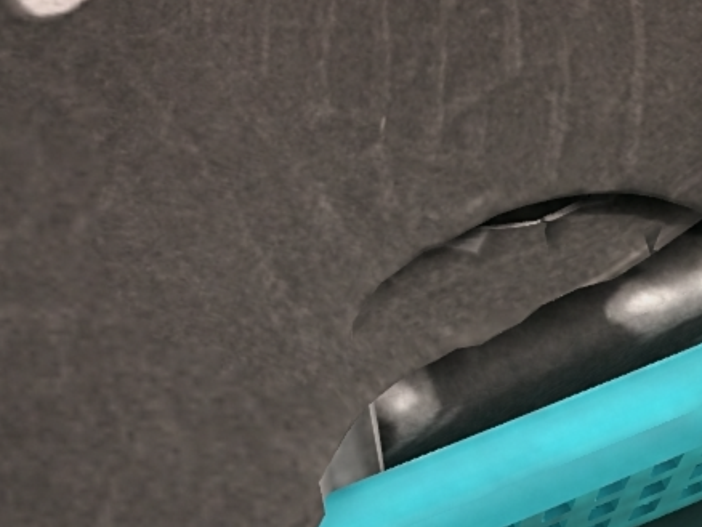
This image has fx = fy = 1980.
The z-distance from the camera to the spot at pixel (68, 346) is 29.1 cm.
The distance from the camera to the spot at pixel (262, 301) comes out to 29.6 cm.
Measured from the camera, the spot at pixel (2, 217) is 30.1 cm away.
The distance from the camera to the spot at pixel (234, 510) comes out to 27.7 cm.
